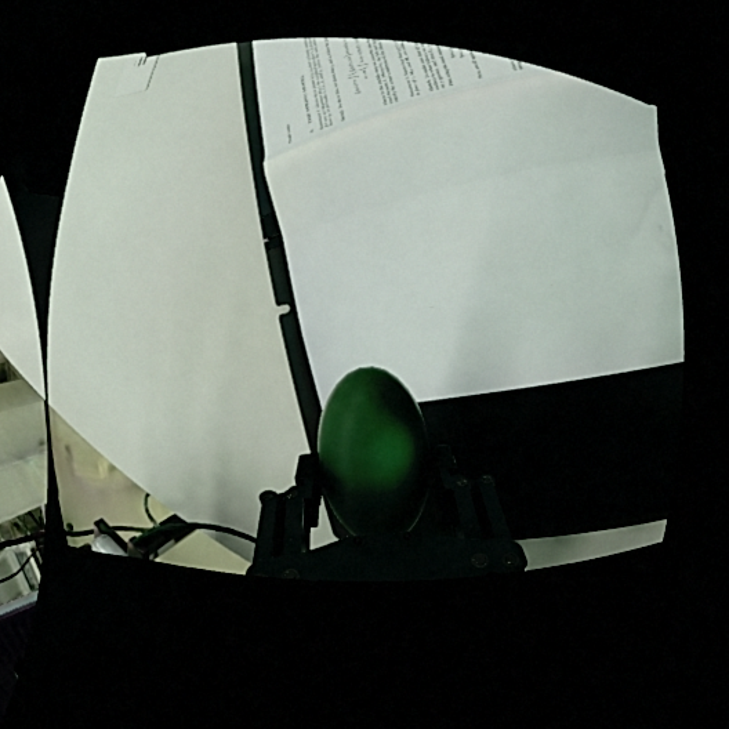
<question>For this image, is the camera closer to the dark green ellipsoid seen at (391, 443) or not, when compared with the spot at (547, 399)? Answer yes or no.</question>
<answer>Yes</answer>
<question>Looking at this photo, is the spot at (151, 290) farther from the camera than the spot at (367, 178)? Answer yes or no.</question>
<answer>Yes</answer>
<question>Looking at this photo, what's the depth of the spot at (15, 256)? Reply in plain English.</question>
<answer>About 47.7 cm from the camera.</answer>
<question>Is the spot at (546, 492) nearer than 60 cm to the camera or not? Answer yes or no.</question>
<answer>Yes</answer>
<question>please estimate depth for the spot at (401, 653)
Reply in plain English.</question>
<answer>1.7 cm from the camera.</answer>
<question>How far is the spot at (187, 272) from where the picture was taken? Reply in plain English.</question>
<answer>Roughly 31.2 cm from the viewpoint.</answer>
